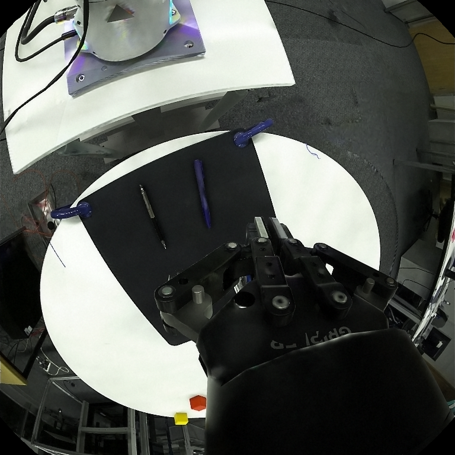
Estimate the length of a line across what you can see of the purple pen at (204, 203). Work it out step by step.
Actual size ≈ 13.2 cm
Endpoints: (197, 160), (208, 228)
Apparent size = √((208 - 197)² + (228 - 160)²) = 69 px
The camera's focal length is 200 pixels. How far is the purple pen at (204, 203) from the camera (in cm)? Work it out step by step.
Distance = focal length · actual size / apparent size = 200 · 13.2 / 69 = 38.3 cm
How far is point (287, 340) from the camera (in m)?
0.062
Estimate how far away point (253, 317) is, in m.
0.072
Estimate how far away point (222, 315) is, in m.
0.073
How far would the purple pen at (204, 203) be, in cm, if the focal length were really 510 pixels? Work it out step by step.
Distance = focal length · actual size / apparent size = 510 · 13.2 / 69 = 97.6 cm
